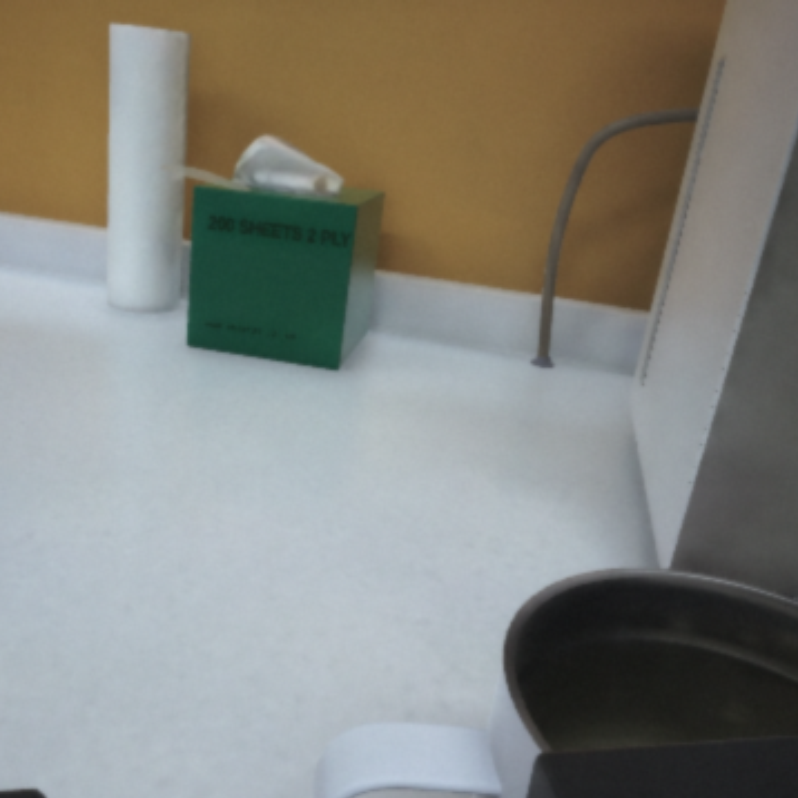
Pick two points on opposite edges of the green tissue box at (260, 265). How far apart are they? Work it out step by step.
Physical size: about 15.6 cm
Endpoints: (249, 356), (278, 136)
Size in pixels = sqrt((278 - 249)^2 + (356 - 136)^2) = 222 px
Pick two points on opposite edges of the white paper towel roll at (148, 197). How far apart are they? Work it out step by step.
Physical size: about 21.4 cm
Endpoints: (147, 313), (150, 26)
Size in pixels = sqrt((150 - 147)^2 + (313 - 26)^2) = 287 px
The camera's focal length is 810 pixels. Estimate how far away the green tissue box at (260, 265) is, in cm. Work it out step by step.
Distance = focal length * physical size / size in pixels = 810 * 15.6 / 222 = 56.9 cm
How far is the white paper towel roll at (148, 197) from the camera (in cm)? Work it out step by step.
Distance = focal length * physical size / size in pixels = 810 * 21.4 / 287 = 60.4 cm
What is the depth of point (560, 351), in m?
0.67
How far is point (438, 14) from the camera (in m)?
0.62
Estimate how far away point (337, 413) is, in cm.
50.4
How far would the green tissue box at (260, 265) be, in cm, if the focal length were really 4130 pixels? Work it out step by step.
Distance = focal length * physical size / size in pixels = 4130 * 15.6 / 222 = 290.2 cm
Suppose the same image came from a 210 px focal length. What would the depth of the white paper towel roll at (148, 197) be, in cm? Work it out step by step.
Distance = focal length * physical size / size in pixels = 210 * 21.4 / 287 = 15.7 cm
